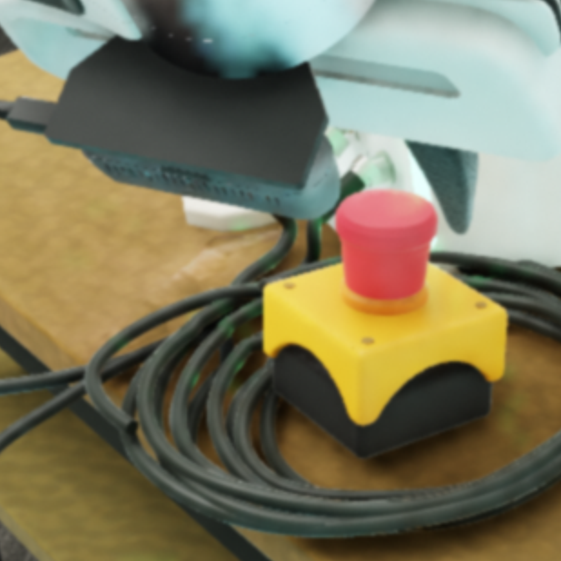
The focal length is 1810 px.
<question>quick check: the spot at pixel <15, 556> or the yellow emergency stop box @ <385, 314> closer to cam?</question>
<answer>yellow emergency stop box @ <385, 314></answer>
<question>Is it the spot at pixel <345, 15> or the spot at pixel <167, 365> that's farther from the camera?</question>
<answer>spot at pixel <167, 365></answer>
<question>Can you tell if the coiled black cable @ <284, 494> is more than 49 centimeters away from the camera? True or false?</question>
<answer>true</answer>
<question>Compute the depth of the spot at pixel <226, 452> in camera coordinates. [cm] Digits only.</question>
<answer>73.9</answer>
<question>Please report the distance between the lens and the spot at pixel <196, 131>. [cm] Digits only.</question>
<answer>55.6</answer>
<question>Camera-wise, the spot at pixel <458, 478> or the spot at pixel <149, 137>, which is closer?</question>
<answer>spot at pixel <149, 137></answer>
